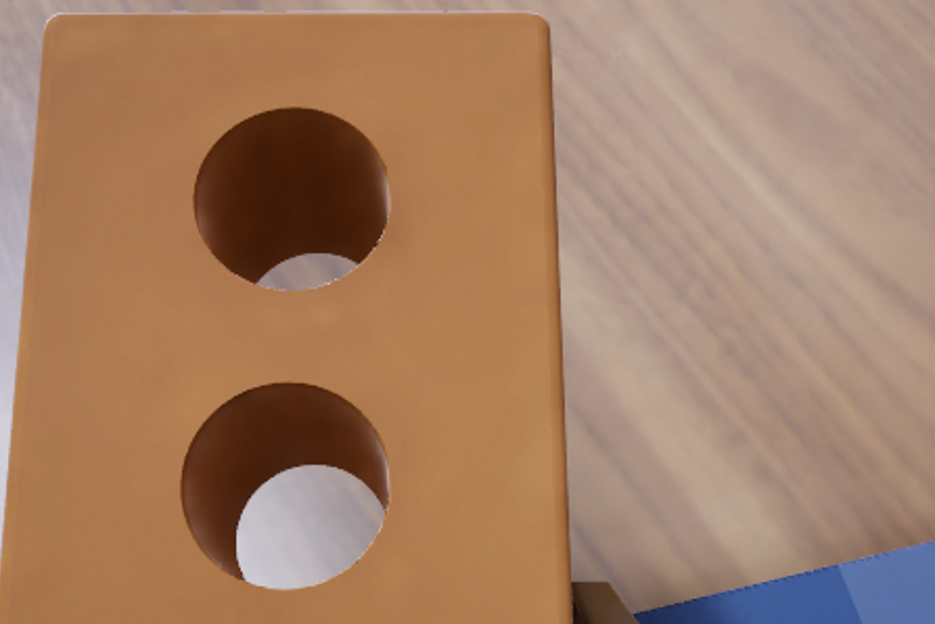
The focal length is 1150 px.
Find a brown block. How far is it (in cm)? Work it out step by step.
Location: (408, 333)
Edge pixels: (10, 425), (564, 425)
Size in the image = 564 - 10 = 554 px
Physical size ≈ 5.2 cm
Distance = focal length × physical size / size in the image = 1150 × 5.2 / 554 = 10.8 cm
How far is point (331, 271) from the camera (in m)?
0.268
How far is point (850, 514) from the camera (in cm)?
23.6
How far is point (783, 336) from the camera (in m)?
0.254
